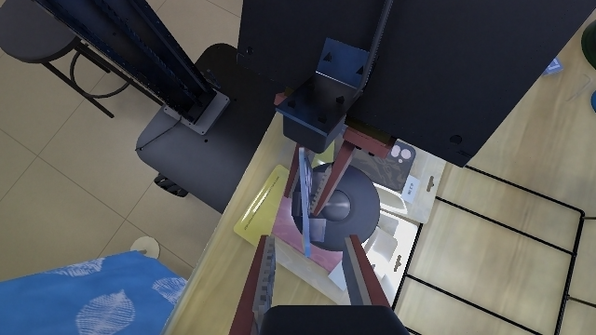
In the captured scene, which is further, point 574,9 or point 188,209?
point 188,209

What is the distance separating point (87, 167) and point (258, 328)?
1512 mm

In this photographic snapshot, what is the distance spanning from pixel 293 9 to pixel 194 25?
150.5 centimetres

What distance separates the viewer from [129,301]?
0.66 metres

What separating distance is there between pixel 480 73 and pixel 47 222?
167.0cm

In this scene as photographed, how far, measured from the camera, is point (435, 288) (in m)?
0.33

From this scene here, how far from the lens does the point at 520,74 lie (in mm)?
86

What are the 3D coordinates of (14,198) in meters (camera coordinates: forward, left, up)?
(1.156, 1.402, -0.154)

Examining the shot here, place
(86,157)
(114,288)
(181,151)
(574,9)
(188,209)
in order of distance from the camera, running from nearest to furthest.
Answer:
(574,9), (114,288), (181,151), (188,209), (86,157)

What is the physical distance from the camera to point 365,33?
0.347 feet

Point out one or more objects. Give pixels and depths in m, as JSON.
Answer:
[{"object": "phone case packet", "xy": [393, 224], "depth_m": 0.344}, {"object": "black wire rack", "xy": [565, 290], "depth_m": 0.323}]

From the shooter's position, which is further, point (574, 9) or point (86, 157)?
point (86, 157)

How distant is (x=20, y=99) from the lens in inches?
49.70

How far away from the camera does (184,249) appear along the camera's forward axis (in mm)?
1076

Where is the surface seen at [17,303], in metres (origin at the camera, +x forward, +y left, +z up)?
(0.487, 0.585, -0.284)

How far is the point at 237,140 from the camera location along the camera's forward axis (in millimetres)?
843

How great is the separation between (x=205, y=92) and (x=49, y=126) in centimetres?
105.3

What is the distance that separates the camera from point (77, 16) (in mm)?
421
